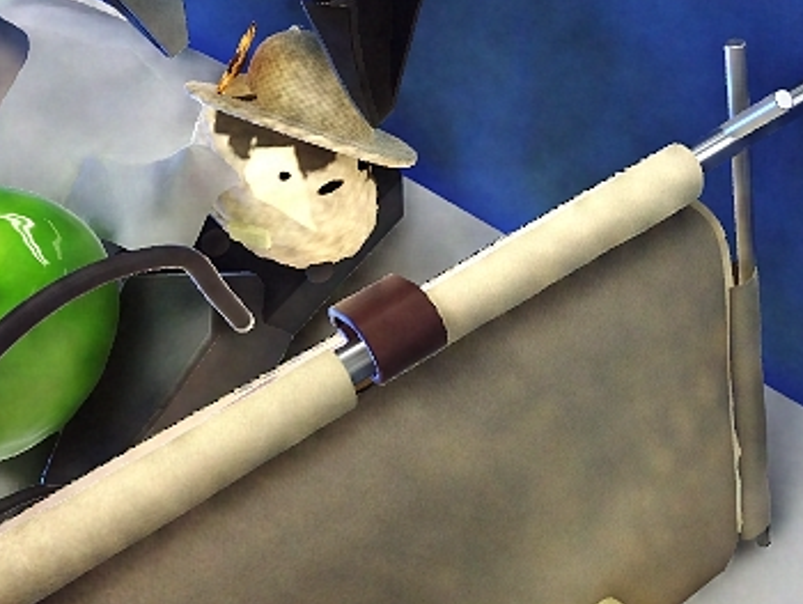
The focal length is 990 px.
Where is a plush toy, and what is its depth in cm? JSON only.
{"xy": [299, 155], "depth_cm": 29.1}
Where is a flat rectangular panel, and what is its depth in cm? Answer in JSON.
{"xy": [276, 499], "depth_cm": 18.6}
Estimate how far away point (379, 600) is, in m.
0.215
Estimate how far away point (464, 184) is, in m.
0.378
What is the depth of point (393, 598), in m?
0.218
